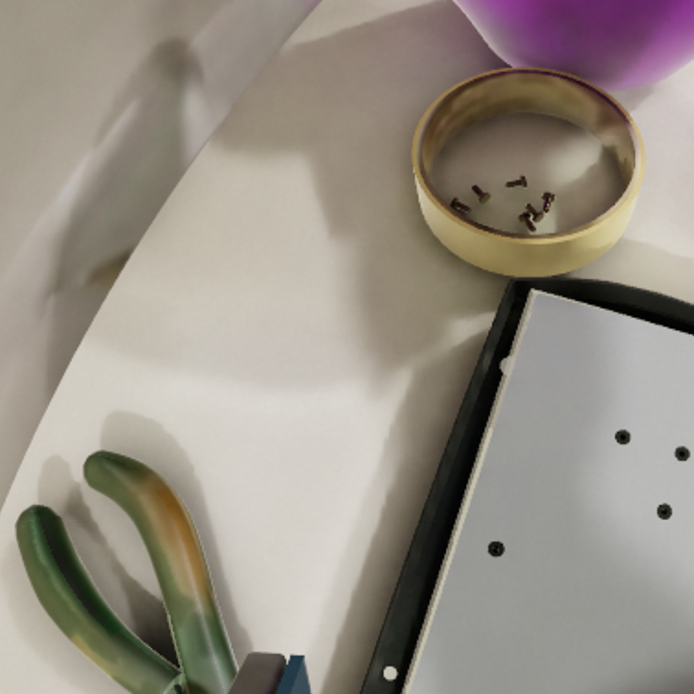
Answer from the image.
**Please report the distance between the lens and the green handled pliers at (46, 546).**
0.221m

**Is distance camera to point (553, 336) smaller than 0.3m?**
yes

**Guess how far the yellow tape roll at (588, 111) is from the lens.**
0.251m

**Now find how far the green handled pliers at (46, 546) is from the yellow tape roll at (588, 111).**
0.261m

